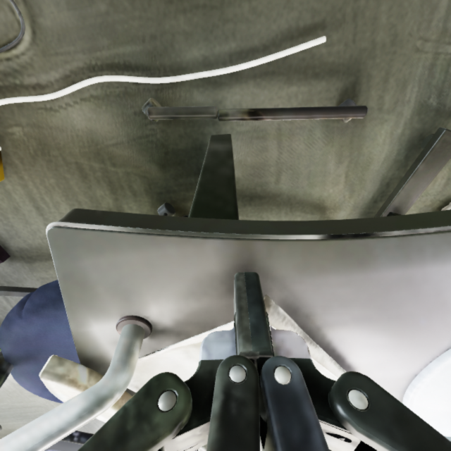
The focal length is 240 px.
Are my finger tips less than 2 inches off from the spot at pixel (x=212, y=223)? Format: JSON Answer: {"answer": true}
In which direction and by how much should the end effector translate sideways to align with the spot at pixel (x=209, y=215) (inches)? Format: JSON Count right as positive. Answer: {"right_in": -1.1}
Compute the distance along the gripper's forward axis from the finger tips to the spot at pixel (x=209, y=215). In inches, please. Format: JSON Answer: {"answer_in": 6.2}
